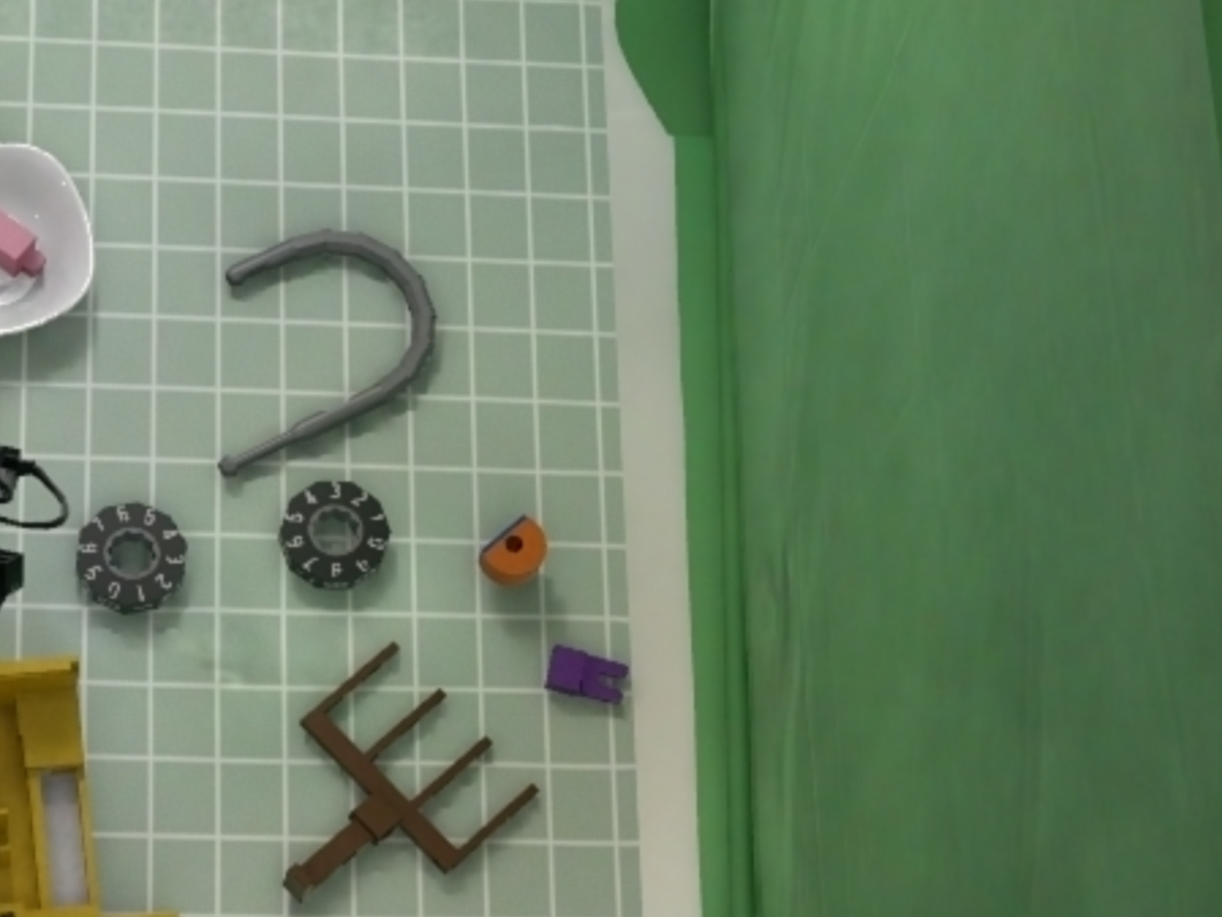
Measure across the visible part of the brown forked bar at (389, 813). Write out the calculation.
Actual size ~ 12.6 cm
Opposite edges: (304, 718), (446, 876)
Size in pixels = sqrt((446 - 304)**2 + (876 - 718)**2) = 212 px
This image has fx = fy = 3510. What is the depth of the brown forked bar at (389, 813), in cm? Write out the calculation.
Depth = focal length * actual size / size in pixels = 3510 * 12.6 / 212 = 208.6 cm
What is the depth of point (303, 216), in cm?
220.1
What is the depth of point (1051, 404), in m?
1.53
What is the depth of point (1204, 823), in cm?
132.2
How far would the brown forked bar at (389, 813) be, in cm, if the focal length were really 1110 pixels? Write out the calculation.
Depth = focal length * actual size / size in pixels = 1110 * 12.6 / 212 = 66.0 cm
